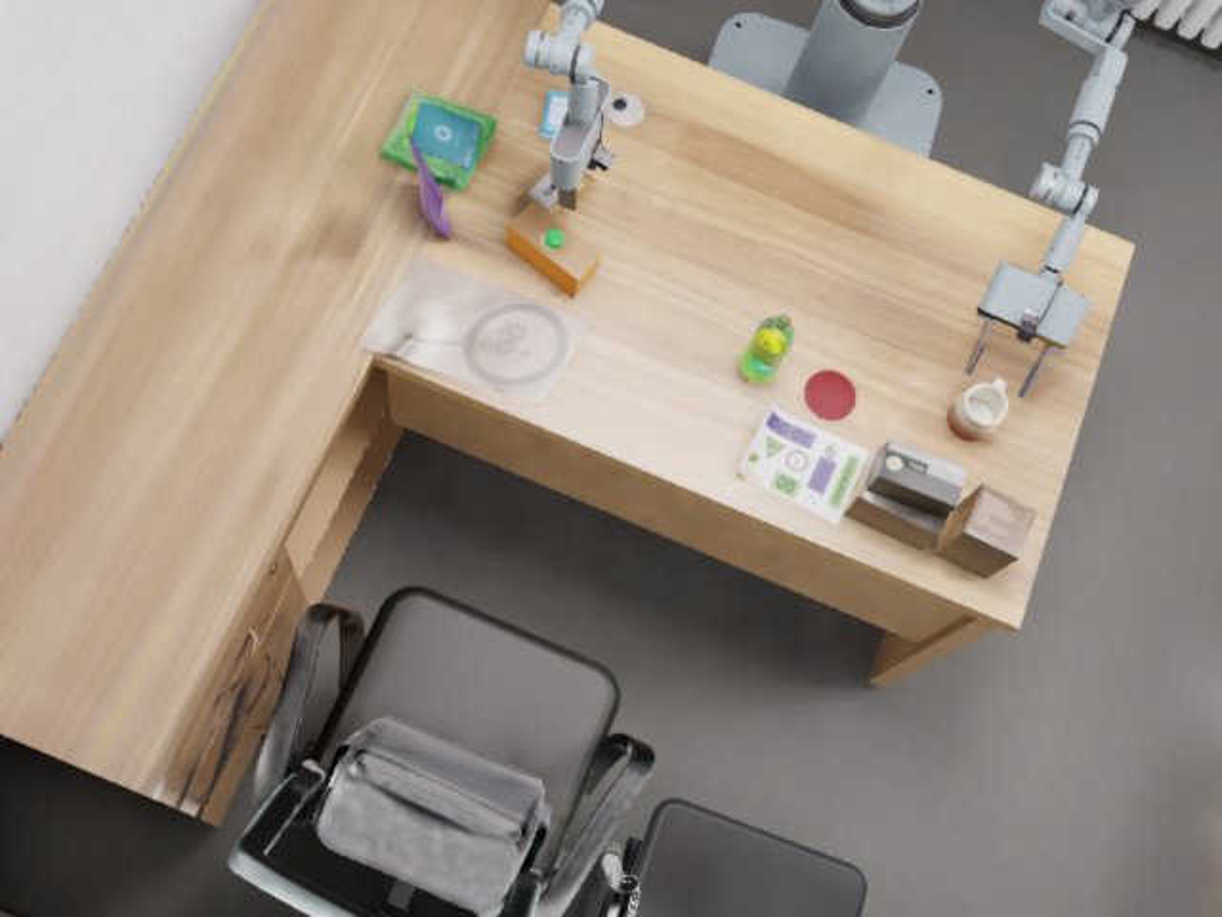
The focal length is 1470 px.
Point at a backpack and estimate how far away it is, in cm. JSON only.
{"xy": [422, 812], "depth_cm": 208.9}
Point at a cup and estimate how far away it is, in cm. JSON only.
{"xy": [988, 405], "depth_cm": 247.0}
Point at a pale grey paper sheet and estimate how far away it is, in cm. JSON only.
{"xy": [484, 314], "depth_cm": 242.8}
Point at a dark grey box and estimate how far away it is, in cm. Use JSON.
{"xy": [923, 482], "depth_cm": 224.9}
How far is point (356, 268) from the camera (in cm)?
243.0
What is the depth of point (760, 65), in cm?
309.7
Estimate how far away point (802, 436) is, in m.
2.42
